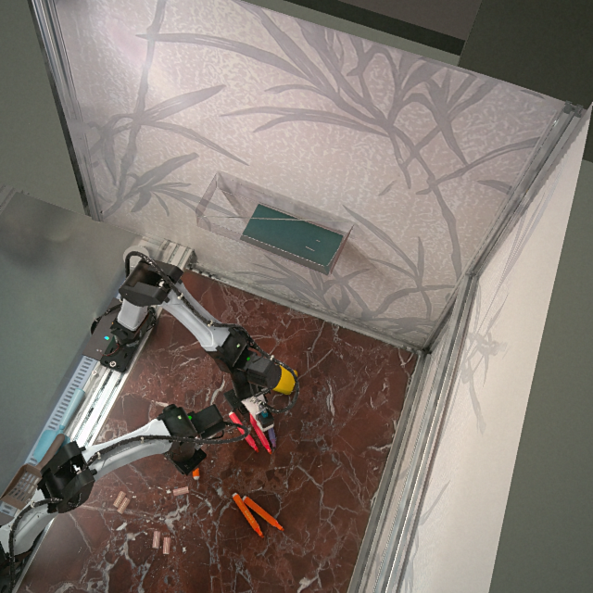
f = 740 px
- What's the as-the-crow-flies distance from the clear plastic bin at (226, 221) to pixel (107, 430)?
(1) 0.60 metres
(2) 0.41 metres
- 1
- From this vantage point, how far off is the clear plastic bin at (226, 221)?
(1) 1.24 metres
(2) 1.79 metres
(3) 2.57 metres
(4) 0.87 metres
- 2
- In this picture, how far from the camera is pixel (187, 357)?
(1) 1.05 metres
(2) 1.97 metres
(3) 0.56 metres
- 2
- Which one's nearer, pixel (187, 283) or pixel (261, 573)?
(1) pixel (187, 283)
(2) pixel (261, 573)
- 2
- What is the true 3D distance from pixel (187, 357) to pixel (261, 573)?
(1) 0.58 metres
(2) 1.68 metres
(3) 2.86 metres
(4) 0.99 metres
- 1
